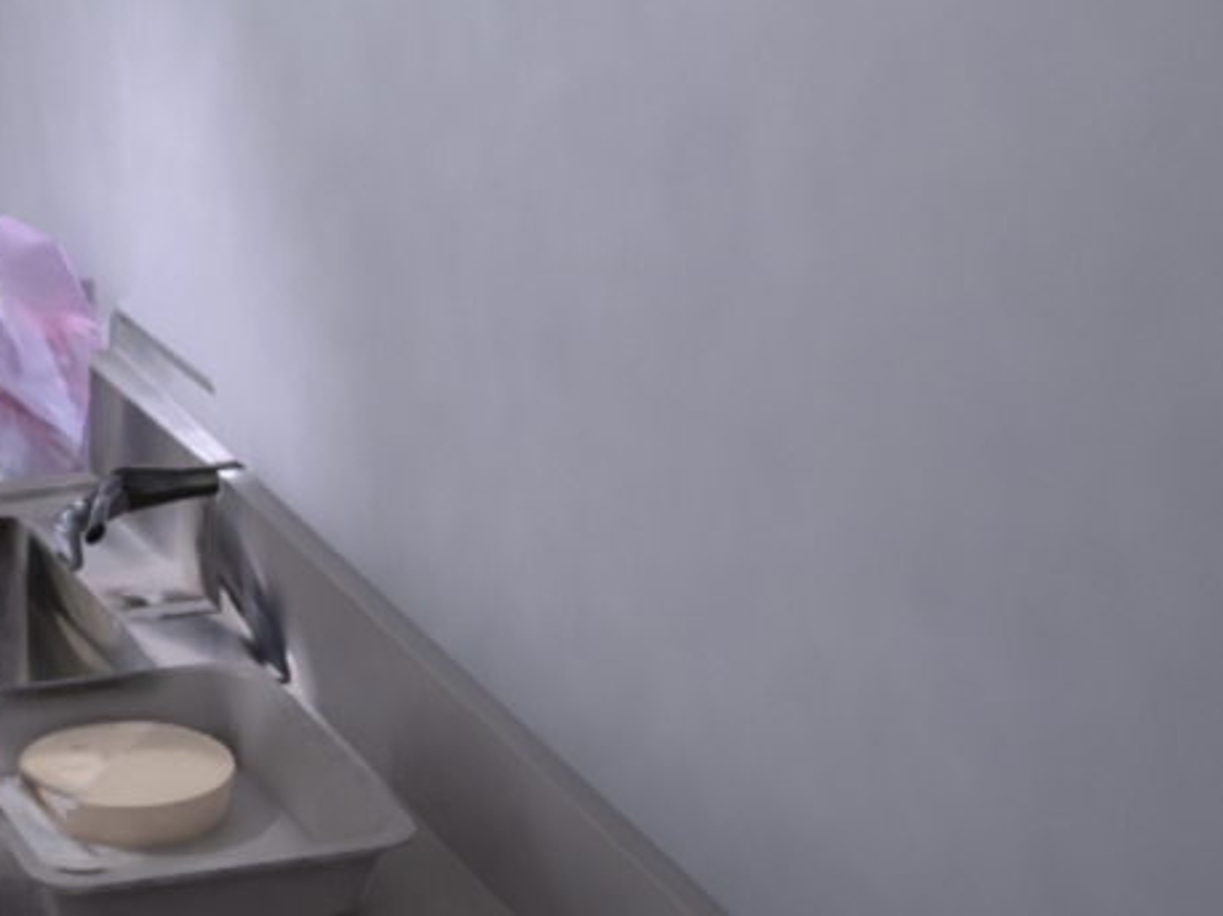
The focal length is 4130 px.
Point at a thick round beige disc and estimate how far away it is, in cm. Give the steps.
Location: (81, 767)
Edges: (22, 783), (231, 783)
Size in pixels = 231 - 22 = 209 px
Real size ~ 14.6 cm
Depth = focal length * real size / size in pixels = 4130 * 14.6 / 209 = 288.5 cm
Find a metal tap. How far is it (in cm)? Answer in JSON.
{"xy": [164, 490], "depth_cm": 326.0}
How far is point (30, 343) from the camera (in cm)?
363.4
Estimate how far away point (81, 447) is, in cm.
363.0
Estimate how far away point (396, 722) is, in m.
2.937
